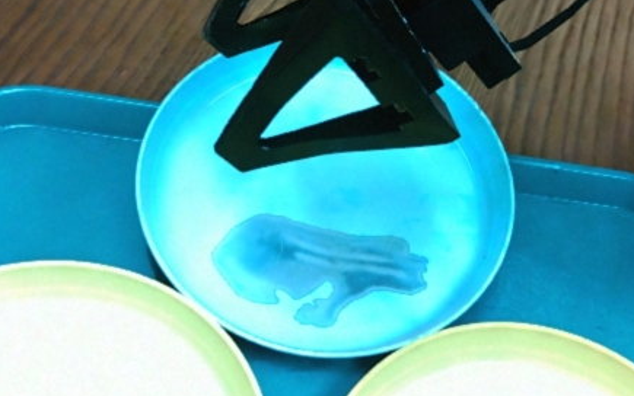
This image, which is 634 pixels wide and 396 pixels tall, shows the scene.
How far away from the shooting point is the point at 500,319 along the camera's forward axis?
1.358ft

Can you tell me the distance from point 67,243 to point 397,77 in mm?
220

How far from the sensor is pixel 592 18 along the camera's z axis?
0.58m

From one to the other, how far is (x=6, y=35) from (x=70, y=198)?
13.1 centimetres

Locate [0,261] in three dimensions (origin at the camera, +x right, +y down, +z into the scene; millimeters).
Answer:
(-146, 29, 407)

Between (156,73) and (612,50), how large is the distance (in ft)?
0.97

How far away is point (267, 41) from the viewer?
0.35 meters

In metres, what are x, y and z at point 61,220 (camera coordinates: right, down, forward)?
(-0.123, 0.011, 0.425)

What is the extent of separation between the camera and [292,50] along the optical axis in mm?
262

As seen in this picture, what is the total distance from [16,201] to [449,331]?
8.62 inches

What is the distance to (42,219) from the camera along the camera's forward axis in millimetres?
424

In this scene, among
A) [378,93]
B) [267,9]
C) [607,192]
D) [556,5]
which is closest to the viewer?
[378,93]

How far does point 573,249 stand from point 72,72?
294 millimetres

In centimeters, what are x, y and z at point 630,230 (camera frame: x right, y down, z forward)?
(17.0, 1.8, 45.7)

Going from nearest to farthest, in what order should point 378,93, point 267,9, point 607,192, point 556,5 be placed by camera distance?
point 378,93 < point 607,192 < point 267,9 < point 556,5

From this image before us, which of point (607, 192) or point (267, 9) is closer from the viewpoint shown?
point (607, 192)

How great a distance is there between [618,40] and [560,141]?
4.52 inches

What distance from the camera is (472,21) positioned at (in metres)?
0.26

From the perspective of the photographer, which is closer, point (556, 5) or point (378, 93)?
point (378, 93)

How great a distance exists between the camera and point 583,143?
1.641 feet

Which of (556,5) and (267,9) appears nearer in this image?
(267,9)

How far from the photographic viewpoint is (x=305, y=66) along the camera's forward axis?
0.26 m

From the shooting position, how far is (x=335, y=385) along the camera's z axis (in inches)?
15.13
